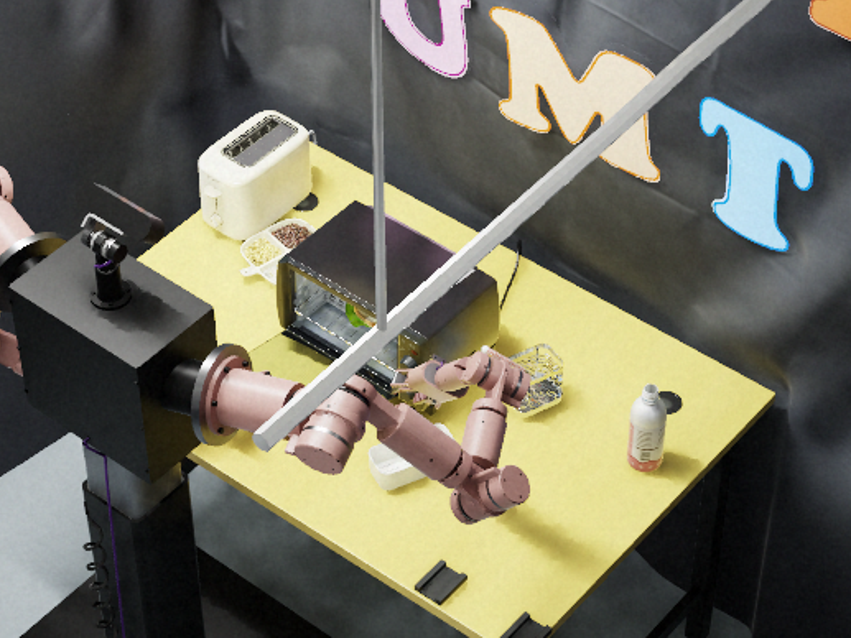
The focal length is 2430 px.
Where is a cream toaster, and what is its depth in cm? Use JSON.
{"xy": [241, 184], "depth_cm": 477.2}
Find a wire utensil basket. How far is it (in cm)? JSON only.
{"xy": [532, 400], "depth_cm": 451.0}
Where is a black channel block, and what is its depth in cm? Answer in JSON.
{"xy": [432, 584], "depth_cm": 425.9}
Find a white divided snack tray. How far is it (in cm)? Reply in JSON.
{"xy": [274, 240], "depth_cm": 486.6}
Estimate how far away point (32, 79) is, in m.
4.800
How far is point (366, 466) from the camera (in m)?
4.461
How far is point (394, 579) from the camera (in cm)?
427.2
